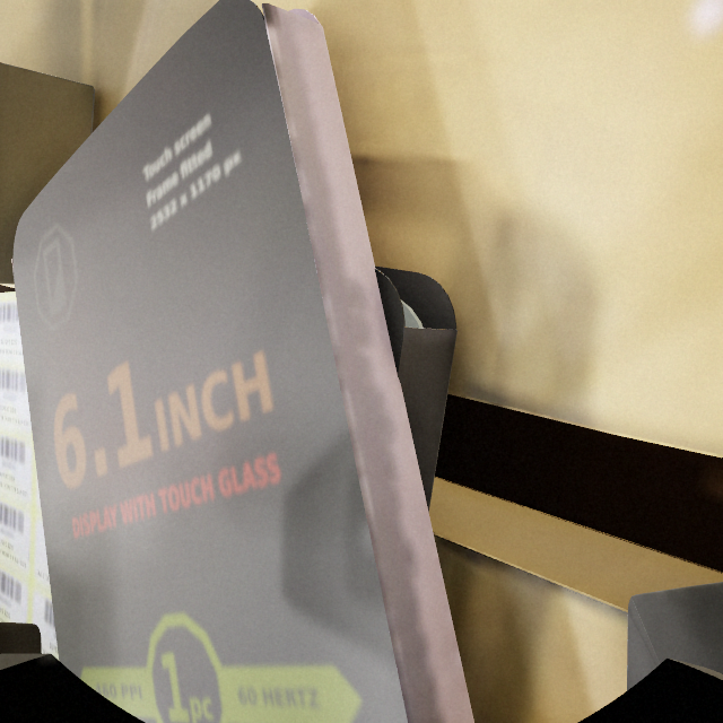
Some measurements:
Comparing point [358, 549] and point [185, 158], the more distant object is point [185, 158].
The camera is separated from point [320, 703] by 0.100 metres.
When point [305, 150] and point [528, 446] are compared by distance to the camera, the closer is point [305, 150].
